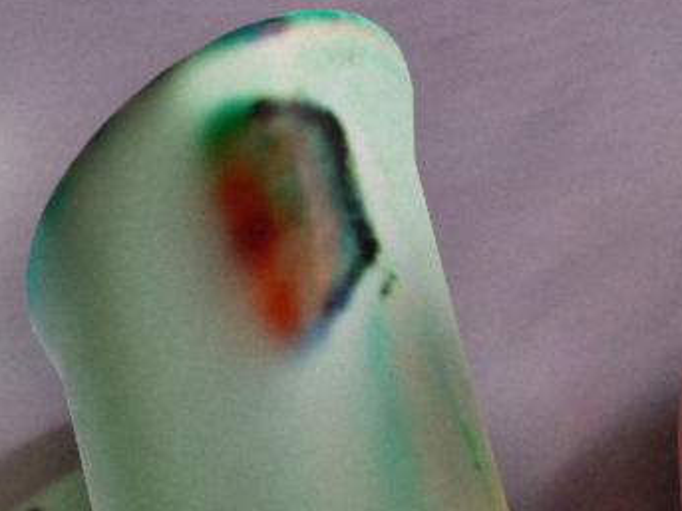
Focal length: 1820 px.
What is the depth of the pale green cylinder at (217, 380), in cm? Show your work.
True span ~ 4.3 cm
Opposite edges: (71, 416), (457, 323)
Span in pixels = sqrt((457 - 71)**2 + (416 - 323)**2) = 397 px
Distance from the camera = focal length * true span / span in pixels = 1820 * 4.3 / 397 = 19.7 cm
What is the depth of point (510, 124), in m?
0.27
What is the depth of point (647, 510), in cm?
22.4
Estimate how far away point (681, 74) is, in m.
0.28
